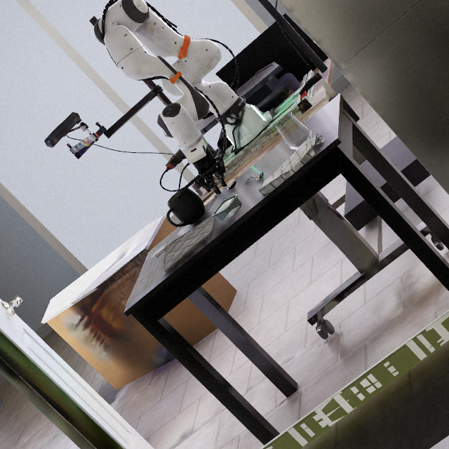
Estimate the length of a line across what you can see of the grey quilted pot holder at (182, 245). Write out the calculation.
True size ≈ 21.3 cm
Edges: (163, 261), (213, 221)
Size in the image = √((213 - 163)² + (261 - 221)²) = 64 px
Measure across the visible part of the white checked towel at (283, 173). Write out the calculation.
True size ≈ 25.7 cm
Edges: (262, 194), (321, 136)
Size in the image = √((321 - 262)² + (194 - 136)²) = 83 px
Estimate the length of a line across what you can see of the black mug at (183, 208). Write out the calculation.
True size ≈ 13.5 cm
Edges: (169, 223), (197, 195)
Size in the image = √((197 - 169)² + (223 - 195)²) = 40 px
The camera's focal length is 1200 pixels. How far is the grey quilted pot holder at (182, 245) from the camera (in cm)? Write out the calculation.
Depth = focal length × true size / size in the image = 1200 × 21.3 / 64 = 399.4 cm
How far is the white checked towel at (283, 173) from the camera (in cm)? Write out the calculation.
Depth = focal length × true size / size in the image = 1200 × 25.7 / 83 = 371.6 cm
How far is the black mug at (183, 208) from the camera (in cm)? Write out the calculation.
Depth = focal length × true size / size in the image = 1200 × 13.5 / 40 = 405.0 cm
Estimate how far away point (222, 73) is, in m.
4.750
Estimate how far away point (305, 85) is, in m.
4.275
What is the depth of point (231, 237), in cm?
372.8
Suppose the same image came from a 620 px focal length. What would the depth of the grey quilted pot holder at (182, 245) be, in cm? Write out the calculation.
Depth = focal length × true size / size in the image = 620 × 21.3 / 64 = 206.3 cm
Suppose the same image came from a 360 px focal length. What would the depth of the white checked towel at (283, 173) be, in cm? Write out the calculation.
Depth = focal length × true size / size in the image = 360 × 25.7 / 83 = 111.5 cm
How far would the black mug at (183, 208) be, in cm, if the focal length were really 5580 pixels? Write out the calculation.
Depth = focal length × true size / size in the image = 5580 × 13.5 / 40 = 1883.2 cm
